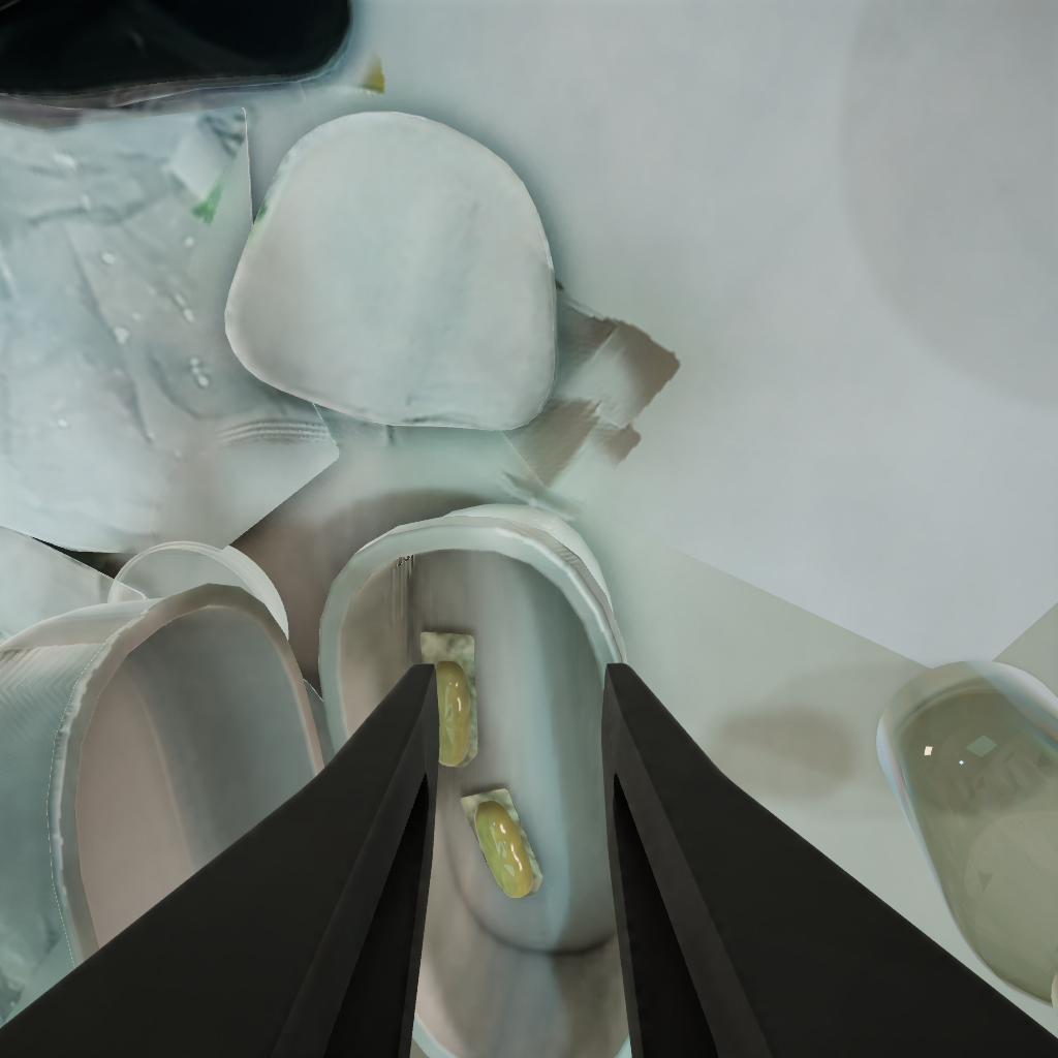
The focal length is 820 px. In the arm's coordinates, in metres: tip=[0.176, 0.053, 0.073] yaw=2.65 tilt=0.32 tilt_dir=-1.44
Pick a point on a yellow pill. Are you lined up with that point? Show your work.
Yellow pill: pixel (511, 839)
Where the gripper would land: (565, 582)
Error right in the image: about -0.017 m
Error up in the image: about -0.085 m
Image right, in the arm's axes = (cos(yaw), sin(yaw)) = (cos(2.65), sin(2.65)) = (-0.882, 0.472)
Image up, in the arm's axes = (-sin(yaw), cos(yaw)) = (-0.472, -0.882)
Move = error right * image right + error up * image up = -0.017 * (-0.882, 0.472) + (-0.085) * (-0.472, -0.882) = (0.055, 0.067) m
Goal = tip + move = (0.176, 0.053) + (0.055, 0.067) = (0.231, 0.120) m
Distance to move = sqrt(0.055^2 + 0.067^2) = 0.087 m
Lined up (within 0.02 m)? 0.087 >= 0.02, so no
